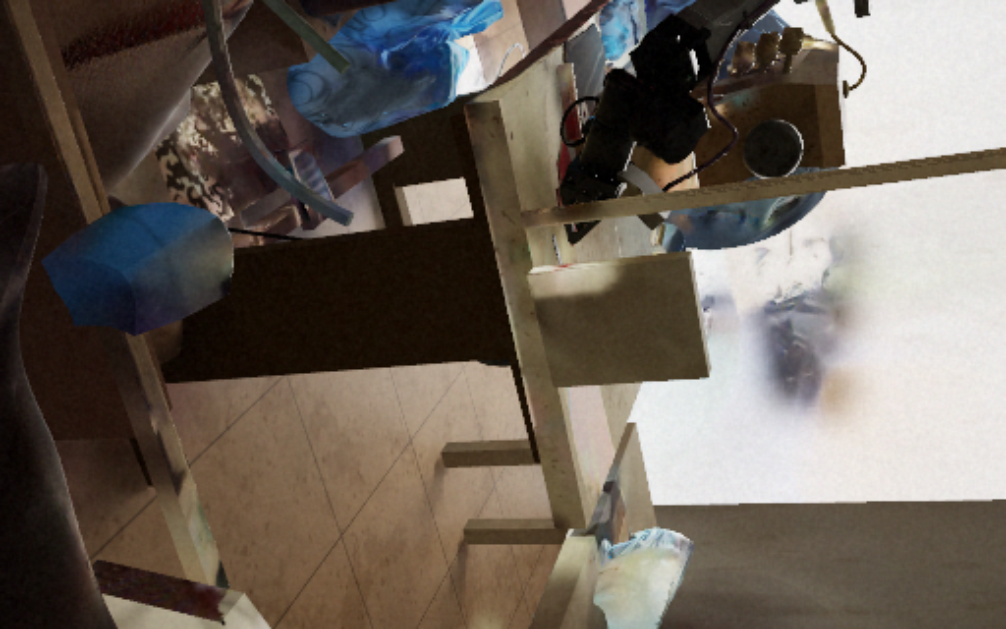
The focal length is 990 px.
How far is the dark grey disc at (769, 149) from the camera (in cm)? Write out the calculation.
Physical size: about 7.3 cm
Endpoints: (742, 149), (801, 149)
Apparent size = 801 - 742 = 59 px
Depth = focal length * physical size / apparent size = 990 * 7.3 / 59 = 122.5 cm
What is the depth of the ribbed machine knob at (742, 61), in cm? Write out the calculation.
Physical size: about 4.8 cm
Endpoints: (740, 78), (746, 41)
Apparent size = sqrt((746 - 740)^2 + (78 - 41)^2) = 37 px
Depth = focal length * physical size / apparent size = 990 * 4.8 / 37 = 128.4 cm
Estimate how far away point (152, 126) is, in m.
1.149
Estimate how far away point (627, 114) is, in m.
1.133
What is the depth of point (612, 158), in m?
1.161
